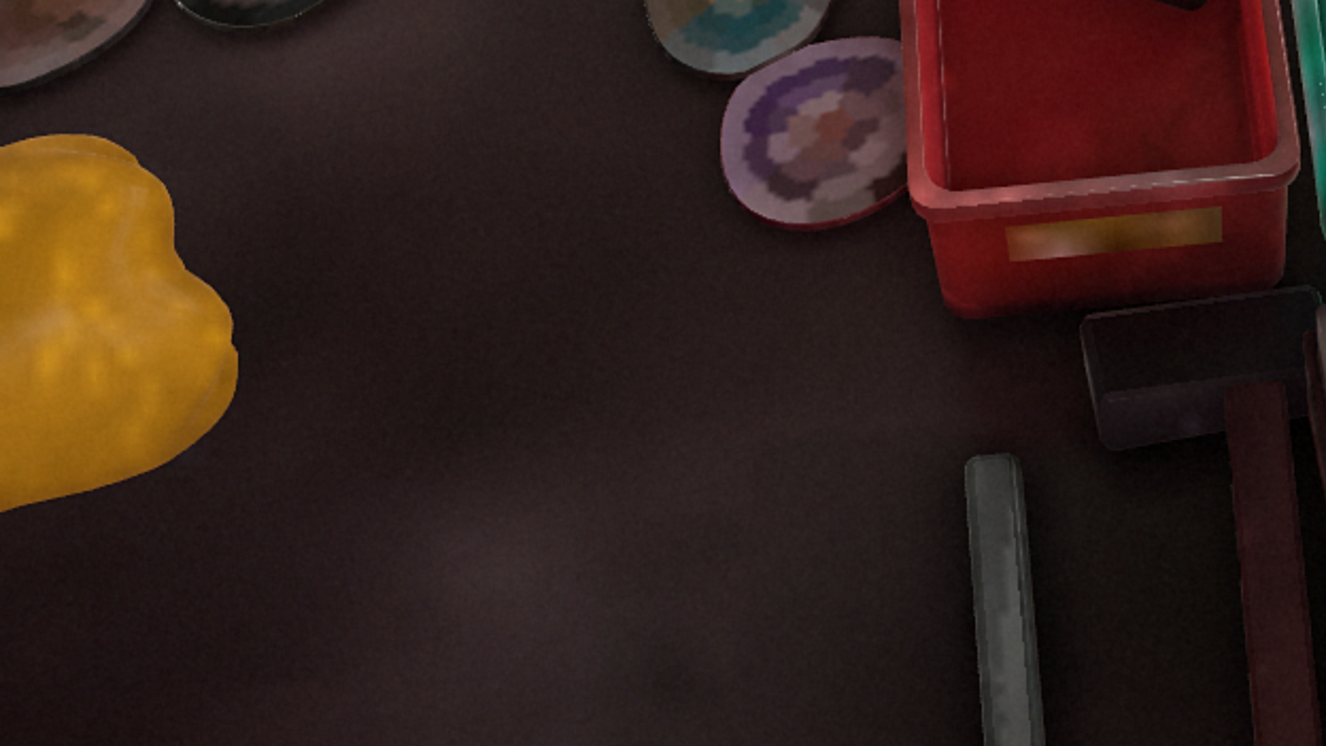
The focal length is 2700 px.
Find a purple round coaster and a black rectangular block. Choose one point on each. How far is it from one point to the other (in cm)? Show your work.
Purple round coaster: pixel (789, 158), depth ~ 73.6 cm
Black rectangular block: pixel (1140, 396), depth ~ 65.3 cm
Offset across the image ~ 10.6 cm
Depth offset = 73.6 - 65.3 = 8.3 cm
Straight-line distance = sqrt(offset across the image**2 + depth offset**2) = sqrt(10.6**2 + 8.3**2) = 13.5 cm
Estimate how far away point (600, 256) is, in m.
0.734
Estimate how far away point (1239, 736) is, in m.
0.627
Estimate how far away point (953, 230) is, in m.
0.663
